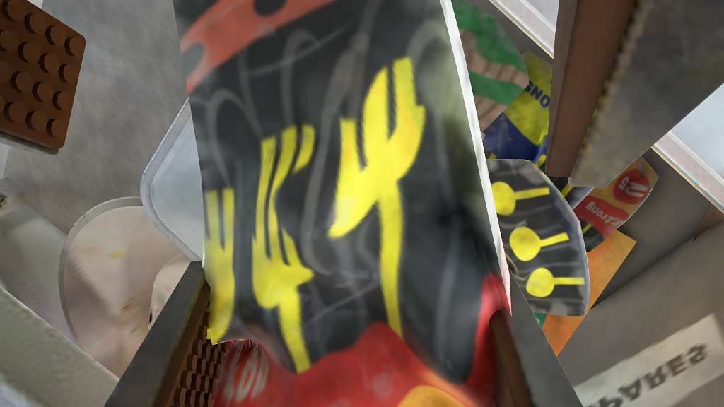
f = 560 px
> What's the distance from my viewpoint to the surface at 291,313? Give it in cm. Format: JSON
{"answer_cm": 11}
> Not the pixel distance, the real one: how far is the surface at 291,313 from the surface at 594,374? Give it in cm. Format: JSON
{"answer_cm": 32}
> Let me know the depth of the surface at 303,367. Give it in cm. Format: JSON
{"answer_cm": 11}
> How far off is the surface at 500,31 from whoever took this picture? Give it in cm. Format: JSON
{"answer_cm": 31}
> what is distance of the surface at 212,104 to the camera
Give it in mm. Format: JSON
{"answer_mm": 113}
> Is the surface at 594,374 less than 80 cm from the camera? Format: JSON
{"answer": true}
